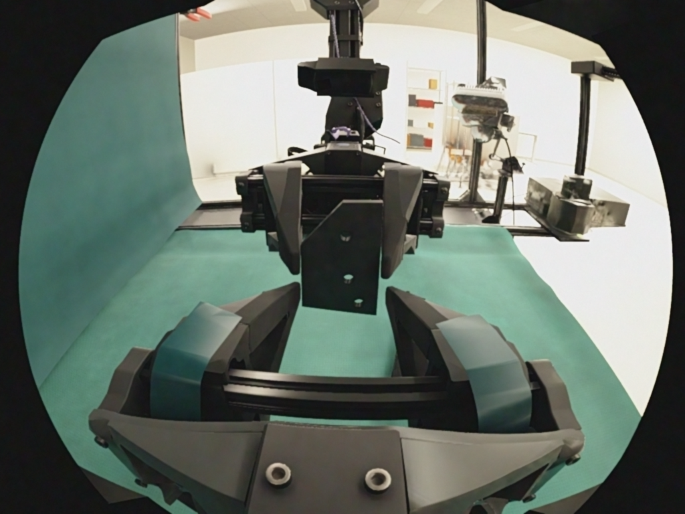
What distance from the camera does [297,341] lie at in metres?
0.34

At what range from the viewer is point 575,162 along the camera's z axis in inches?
20.71

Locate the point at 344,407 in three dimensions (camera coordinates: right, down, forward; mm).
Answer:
(1, 43, 82)

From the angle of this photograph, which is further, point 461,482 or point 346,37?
point 346,37

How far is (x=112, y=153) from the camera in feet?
1.35

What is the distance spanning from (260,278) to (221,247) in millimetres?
143

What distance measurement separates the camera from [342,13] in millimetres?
332

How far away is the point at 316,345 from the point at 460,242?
1.151ft

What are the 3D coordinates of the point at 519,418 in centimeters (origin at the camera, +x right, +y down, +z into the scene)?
(4.9, 4.5, 6.9)

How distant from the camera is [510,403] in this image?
0.231 ft

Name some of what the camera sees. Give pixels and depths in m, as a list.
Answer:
- plate [352,252]: 0.143 m

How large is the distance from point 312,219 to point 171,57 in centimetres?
66.9

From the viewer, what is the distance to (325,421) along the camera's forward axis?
24.9 cm

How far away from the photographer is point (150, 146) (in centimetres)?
52.8

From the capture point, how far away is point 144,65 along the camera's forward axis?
0.45 m

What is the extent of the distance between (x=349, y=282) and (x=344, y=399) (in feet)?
0.25

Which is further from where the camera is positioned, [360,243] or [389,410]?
[360,243]

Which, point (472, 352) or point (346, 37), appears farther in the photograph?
point (346, 37)
